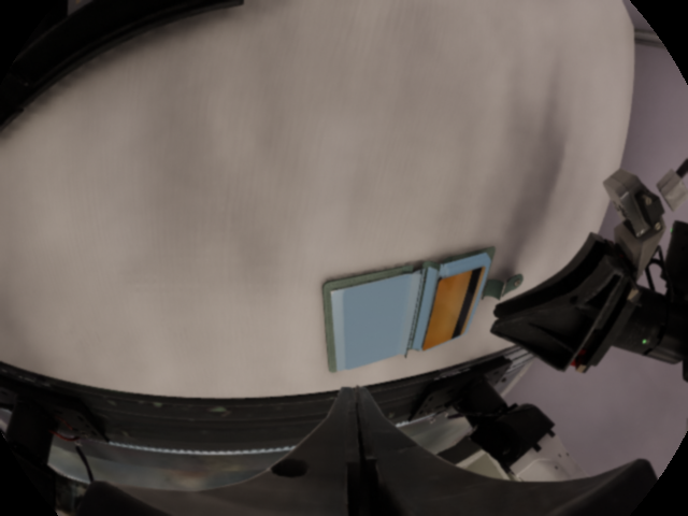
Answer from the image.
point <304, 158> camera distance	13.5 cm
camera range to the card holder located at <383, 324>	21.1 cm
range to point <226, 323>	17.0 cm
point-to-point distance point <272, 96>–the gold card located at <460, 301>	21.3 cm
